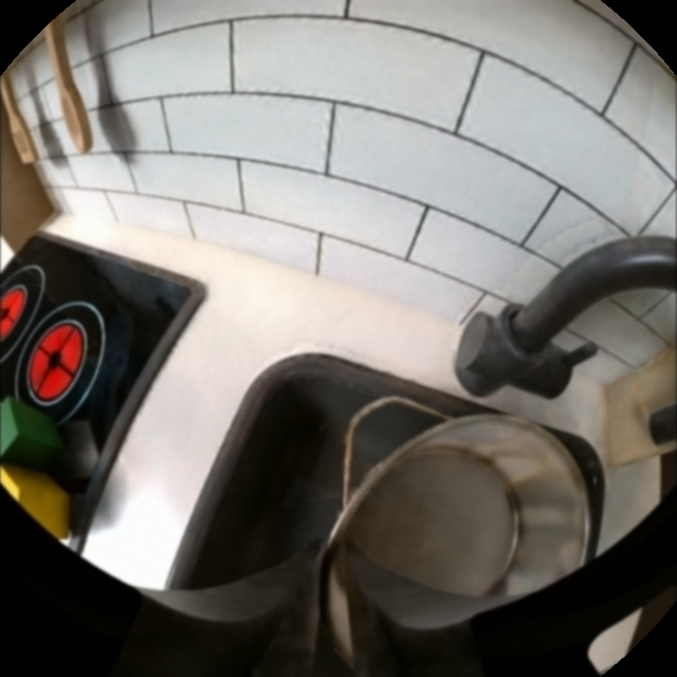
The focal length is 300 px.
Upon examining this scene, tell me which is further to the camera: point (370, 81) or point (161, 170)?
point (161, 170)

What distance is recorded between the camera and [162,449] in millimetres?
124

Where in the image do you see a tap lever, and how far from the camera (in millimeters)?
(572, 359), 119 millimeters

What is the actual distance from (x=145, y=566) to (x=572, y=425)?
10.60 inches

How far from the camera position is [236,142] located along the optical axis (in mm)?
120

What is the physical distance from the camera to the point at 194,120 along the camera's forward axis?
11.1 cm

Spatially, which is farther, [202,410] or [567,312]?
[202,410]

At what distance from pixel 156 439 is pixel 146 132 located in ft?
0.583

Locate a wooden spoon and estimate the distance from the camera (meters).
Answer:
(85, 138), 0.099 meters

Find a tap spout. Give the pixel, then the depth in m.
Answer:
[582, 291], 0.082 m

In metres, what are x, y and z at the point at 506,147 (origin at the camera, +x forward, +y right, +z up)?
(0.084, 0.065, 0.074)

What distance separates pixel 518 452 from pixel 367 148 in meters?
0.153

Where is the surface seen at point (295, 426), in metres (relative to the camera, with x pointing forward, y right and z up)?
(0.187, -0.028, -0.058)

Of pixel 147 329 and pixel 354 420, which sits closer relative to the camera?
pixel 354 420

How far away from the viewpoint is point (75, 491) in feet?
0.322

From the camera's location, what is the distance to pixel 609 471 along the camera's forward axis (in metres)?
0.136

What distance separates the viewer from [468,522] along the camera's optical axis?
4.92 inches

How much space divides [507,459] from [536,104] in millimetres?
159

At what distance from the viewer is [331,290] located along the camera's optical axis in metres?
0.184

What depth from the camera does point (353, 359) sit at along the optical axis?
162 mm
